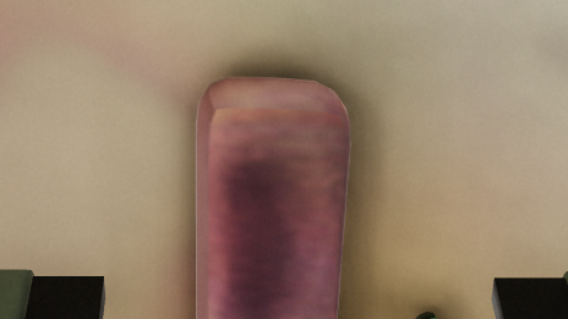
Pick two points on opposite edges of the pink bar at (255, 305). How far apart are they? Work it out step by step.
Real size ≈ 1.8 cm
Edge pixels: (196, 301), (337, 312)
Apparent size = √((337 - 196)² + (312 - 301)²) = 141 px
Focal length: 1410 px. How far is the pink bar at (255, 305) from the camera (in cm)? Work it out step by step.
Depth = focal length × real size / apparent size = 1410 × 1.8 / 141 = 18.0 cm
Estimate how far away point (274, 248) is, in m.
0.174
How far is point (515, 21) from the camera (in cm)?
16.7
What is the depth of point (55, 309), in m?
0.144
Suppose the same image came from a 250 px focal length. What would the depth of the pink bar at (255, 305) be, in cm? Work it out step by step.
Depth = focal length × real size / apparent size = 250 × 1.8 / 141 = 3.2 cm
